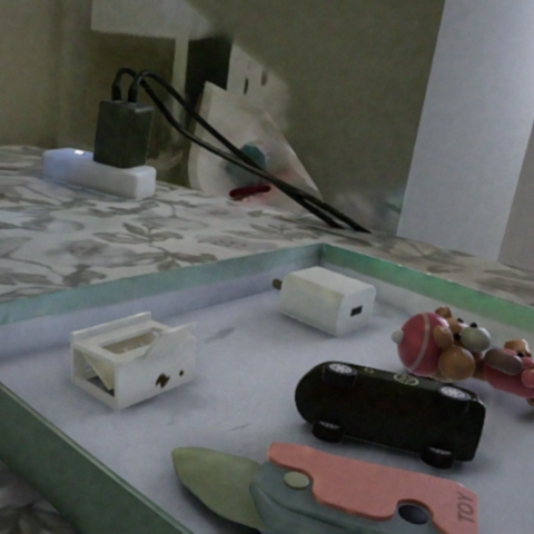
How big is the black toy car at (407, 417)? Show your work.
True span ≈ 7.6 cm
Endpoints: (295, 391), (481, 435)
Apparent span = √((481 - 295)² + (435 - 391)²) = 191 px
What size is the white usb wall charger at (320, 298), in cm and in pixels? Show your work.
True span ≈ 6.4 cm
Endpoints: (272, 281), (370, 316)
Apparent span = √((370 - 272)² + (316 - 281)²) = 104 px
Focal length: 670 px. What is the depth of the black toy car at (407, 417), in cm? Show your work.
Depth = focal length · true span / apparent span = 670 · 7.6 / 191 = 26.7 cm
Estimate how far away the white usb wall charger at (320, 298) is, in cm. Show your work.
Depth = focal length · true span / apparent span = 670 · 6.4 / 104 = 41.2 cm
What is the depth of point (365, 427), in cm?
27.7
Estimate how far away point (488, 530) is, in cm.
23.7
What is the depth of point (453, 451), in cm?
27.1
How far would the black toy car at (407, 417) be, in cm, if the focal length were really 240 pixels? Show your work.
Depth = focal length · true span / apparent span = 240 · 7.6 / 191 = 9.5 cm
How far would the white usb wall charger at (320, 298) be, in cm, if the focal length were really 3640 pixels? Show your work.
Depth = focal length · true span / apparent span = 3640 · 6.4 / 104 = 224.0 cm
